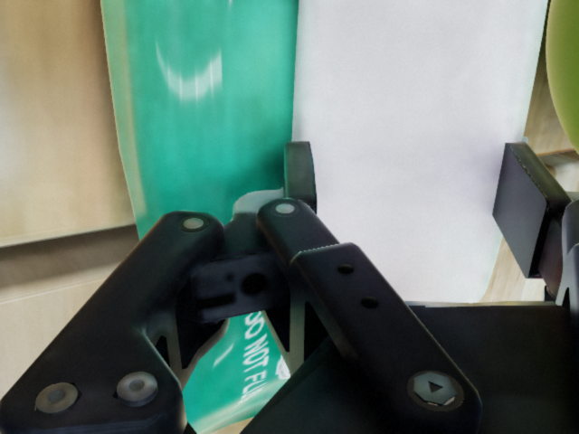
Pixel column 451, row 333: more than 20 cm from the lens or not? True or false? false
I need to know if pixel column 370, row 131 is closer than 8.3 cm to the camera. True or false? false
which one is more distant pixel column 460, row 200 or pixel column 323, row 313 pixel column 460, row 200
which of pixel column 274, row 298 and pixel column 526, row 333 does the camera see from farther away pixel column 274, row 298
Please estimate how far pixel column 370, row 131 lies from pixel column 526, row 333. ~8 cm
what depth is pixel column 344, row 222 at ~18 cm
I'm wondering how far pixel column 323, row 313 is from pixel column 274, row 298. ~4 cm
